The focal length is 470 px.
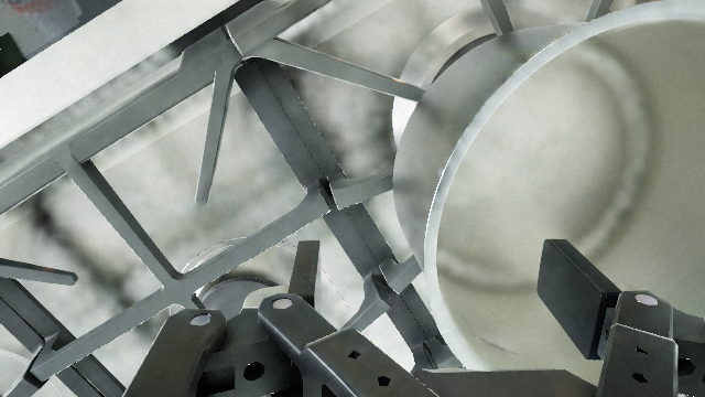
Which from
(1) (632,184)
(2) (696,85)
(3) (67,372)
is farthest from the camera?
(3) (67,372)

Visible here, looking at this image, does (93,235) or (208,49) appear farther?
(93,235)

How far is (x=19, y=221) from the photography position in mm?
332

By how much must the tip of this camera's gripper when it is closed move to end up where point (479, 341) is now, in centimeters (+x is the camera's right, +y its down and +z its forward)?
(3.3, 4.7, 5.1)

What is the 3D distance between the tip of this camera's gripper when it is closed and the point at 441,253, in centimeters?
12.3

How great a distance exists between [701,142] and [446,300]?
0.15 m

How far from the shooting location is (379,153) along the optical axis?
34.9 cm

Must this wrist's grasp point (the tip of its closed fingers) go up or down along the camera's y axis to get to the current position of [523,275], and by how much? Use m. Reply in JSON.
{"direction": "down", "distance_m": 0.029}

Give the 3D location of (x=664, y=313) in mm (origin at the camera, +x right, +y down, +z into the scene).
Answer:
(74, 27, 111)

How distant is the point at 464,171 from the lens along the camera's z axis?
0.27 meters

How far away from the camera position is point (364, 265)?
1.072 ft

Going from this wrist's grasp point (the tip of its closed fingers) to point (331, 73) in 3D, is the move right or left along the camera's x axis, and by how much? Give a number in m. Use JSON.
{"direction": "left", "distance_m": 0.038}

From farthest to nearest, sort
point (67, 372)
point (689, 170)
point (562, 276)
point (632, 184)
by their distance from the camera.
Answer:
1. point (67, 372)
2. point (632, 184)
3. point (689, 170)
4. point (562, 276)

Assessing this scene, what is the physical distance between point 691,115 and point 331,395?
0.24 m

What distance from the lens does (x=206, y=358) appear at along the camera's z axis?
0.329 ft

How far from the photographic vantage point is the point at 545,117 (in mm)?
269

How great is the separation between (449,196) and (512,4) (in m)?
0.15

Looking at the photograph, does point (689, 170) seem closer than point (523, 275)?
Yes

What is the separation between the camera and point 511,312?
0.27 metres

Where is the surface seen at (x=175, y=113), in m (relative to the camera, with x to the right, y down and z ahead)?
(-0.121, -0.058, 0.322)

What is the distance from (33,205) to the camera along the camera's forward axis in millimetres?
331

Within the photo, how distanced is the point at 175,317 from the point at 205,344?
0.045 feet

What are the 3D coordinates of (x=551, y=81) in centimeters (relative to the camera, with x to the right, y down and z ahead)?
(11.1, -6.5, 26.3)

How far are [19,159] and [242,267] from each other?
159 millimetres

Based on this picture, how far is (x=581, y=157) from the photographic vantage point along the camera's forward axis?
0.28 m

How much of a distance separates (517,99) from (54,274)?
0.924 ft

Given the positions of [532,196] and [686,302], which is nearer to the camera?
[686,302]
